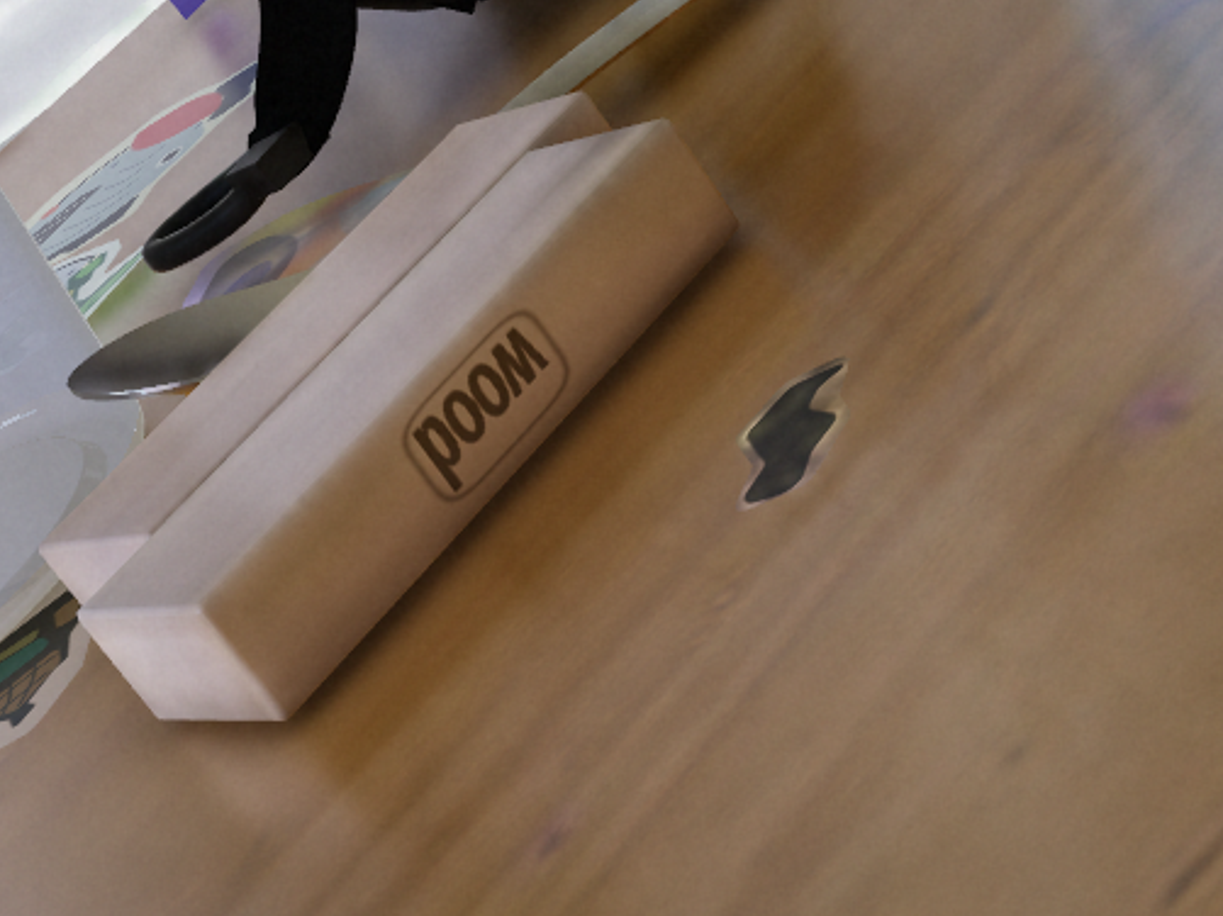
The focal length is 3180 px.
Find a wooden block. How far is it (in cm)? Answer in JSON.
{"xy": [537, 310], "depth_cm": 31.3}
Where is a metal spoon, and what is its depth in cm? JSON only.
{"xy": [602, 45], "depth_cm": 38.6}
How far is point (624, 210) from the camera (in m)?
0.319
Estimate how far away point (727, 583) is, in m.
0.263
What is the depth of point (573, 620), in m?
0.276
